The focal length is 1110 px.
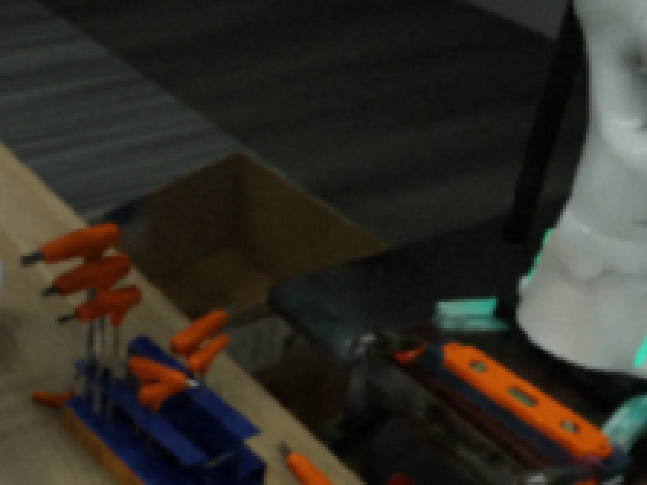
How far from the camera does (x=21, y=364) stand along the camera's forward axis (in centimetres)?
124.1

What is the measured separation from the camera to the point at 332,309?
129.6 cm

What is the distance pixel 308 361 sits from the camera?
1933 mm

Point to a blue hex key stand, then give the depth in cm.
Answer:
[201,428], 111.5 cm

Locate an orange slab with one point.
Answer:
(573, 439)

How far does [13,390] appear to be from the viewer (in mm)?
1199

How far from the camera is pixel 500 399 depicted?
113.9 cm

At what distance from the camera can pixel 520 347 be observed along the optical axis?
126.9 centimetres

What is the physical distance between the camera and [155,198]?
2.031 meters
